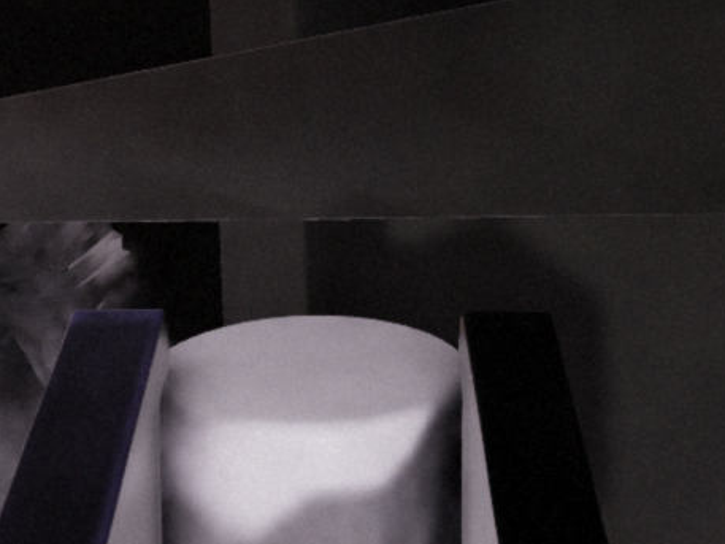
Looking at this photo, what's the depth of the spot at pixel 603,30? (in centimeters)
about 12.1 centimetres
i need the depth for the spot at pixel 49,359
(in centimeters)
about 32.1 centimetres
nearer the camera? the spot at pixel 210,65 or the spot at pixel 556,481
the spot at pixel 556,481
depth from camera for the spot at pixel 195,289
(in centimeters)
about 42.5 centimetres
For the log: distance between the spot at pixel 603,30 and the spot at pixel 208,68? (in centimeters)
about 6.6 centimetres
Check whether the distance from the camera to the spot at pixel 208,68 exceeds 12 centimetres. Reply YES or NO.
YES
What distance is the spot at pixel 378,51 from the camera at? (in centimeters)
about 14.7 centimetres
